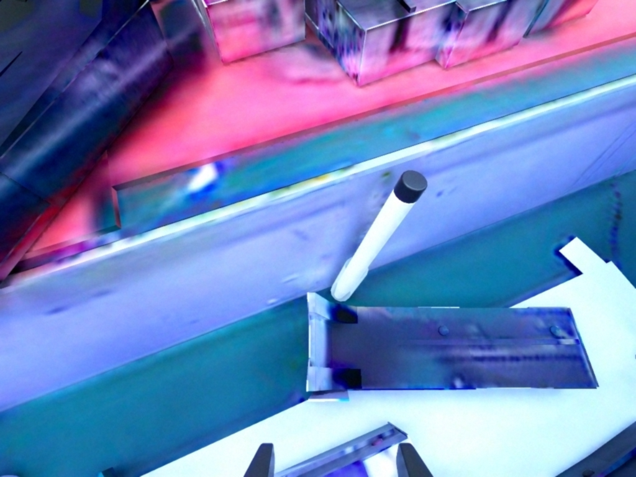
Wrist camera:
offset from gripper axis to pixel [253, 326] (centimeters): left 5 and down 3
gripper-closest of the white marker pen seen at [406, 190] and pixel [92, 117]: white marker pen seen at [406, 190]
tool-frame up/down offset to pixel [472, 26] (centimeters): up 14
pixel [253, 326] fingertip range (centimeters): 12
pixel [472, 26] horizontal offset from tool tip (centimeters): right 6
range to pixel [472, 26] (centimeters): 13
